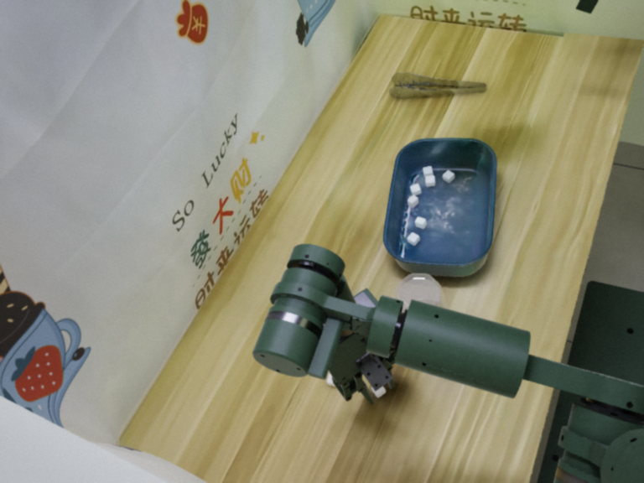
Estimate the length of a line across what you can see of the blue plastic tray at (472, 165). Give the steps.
Physical size ≈ 16.9 cm
Edges: (387, 202), (494, 209)
Apparent size = √((494 − 387)² + (209 − 202)²) = 107 px
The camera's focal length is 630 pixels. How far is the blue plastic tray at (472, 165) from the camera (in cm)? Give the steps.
Depth = focal length × physical size / apparent size = 630 × 16.9 / 107 = 99.5 cm
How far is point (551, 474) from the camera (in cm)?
118.9
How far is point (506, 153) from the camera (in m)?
1.102
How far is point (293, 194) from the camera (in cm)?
117.2
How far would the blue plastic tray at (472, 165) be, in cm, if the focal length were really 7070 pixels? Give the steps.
Depth = focal length × physical size / apparent size = 7070 × 16.9 / 107 = 1116.7 cm
